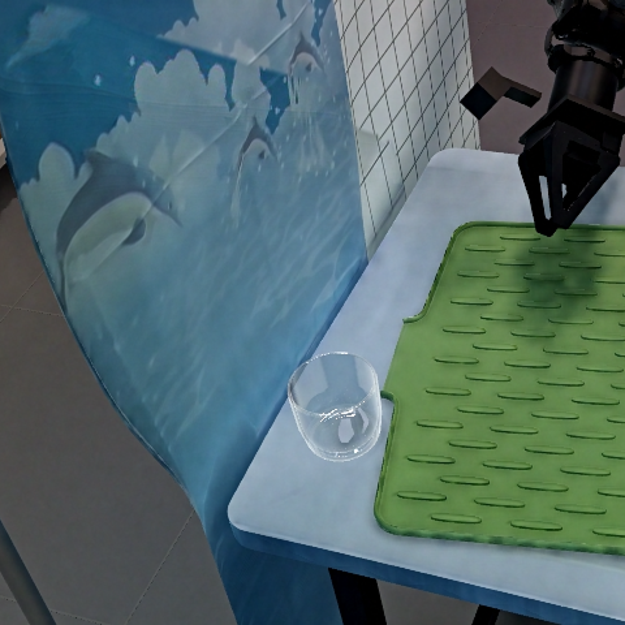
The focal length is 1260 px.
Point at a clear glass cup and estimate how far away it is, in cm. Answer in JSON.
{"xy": [343, 379], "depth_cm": 110.1}
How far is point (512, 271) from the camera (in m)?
1.237
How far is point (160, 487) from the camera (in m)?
2.078
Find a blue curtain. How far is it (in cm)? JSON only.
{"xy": [61, 285], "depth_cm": 84.5}
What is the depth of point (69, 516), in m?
2.054
